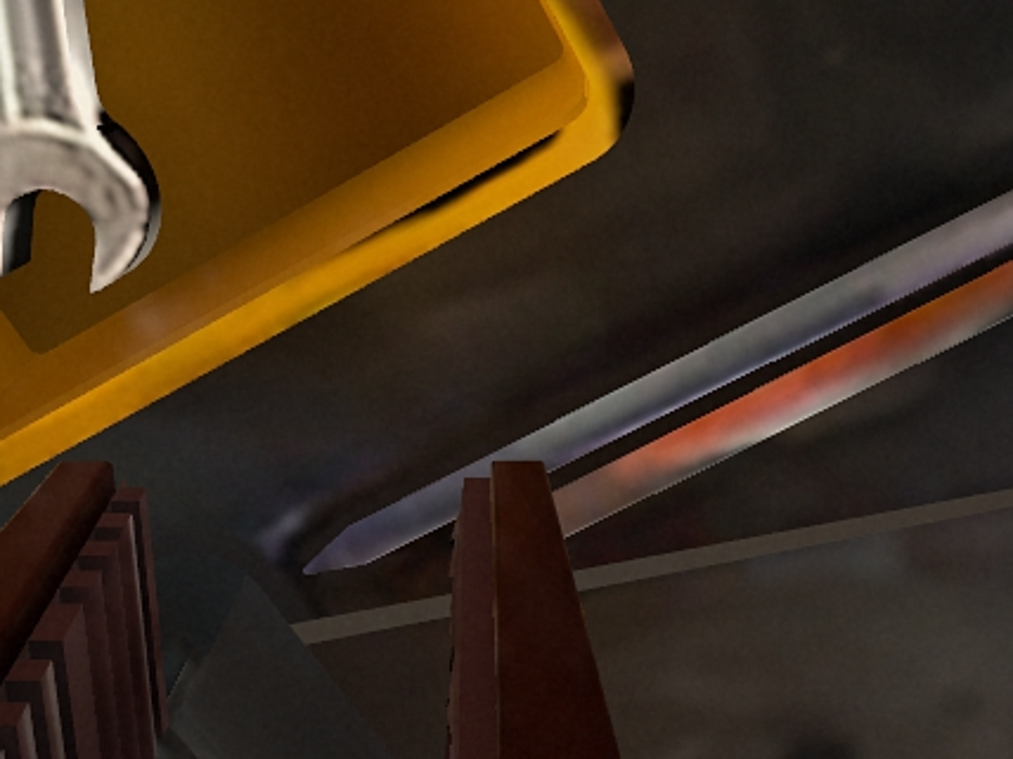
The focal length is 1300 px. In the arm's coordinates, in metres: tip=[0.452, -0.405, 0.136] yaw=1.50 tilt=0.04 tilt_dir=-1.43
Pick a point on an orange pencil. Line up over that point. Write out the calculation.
Orange pencil: at (640, 478)
Spot straight below the gripper: (414, 241)
Offset right in the picture ≈ 0.035 m
Offset up in the picture ≈ -0.035 m
Picture right, in the arm's axes = (cos(yaw), sin(yaw)) = (cos(1.50), sin(1.50)) = (0.071, 0.997)
Picture up, in the arm's axes = (-sin(yaw), cos(yaw)) = (-0.997, 0.071)
Move = offset right × picture right + offset up × picture up = 0.035 × (0.071, 0.997) + (-0.035) × (-0.997, 0.071) = (0.037, 0.032) m
Target = tip + move = (0.452, -0.405) + (0.037, 0.032) = (0.489, -0.373) m
Length of the move = √(0.037² + 0.032²) = 0.049 m
Lined up before the move (within 0.02 m)? 0.049 ≥ 0.02, so no
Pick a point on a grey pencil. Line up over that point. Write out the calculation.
Grey pencil: at (422, 507)
Spot straight below the gripper: (414, 241)
Offset right in the picture ≈ 0.001 m
Offset up in the picture ≈ -0.041 m
Picture right, in the arm's axes = (cos(yaw), sin(yaw)) = (cos(1.50), sin(1.50)) = (0.071, 0.997)
Picture up, in the arm's axes = (-sin(yaw), cos(yaw)) = (-0.997, 0.071)
Move = offset right × picture right + offset up × picture up = 0.001 × (0.071, 0.997) + (-0.041) × (-0.997, 0.071) = (0.041, -0.002) m
Target = tip + move = (0.452, -0.405) + (0.041, -0.002) = (0.493, -0.407) m
Length of the move = √(0.041² + (-0.002)²) = 0.041 m
Lined up before the move (within 0.02 m)? 0.041 ≥ 0.02, so no
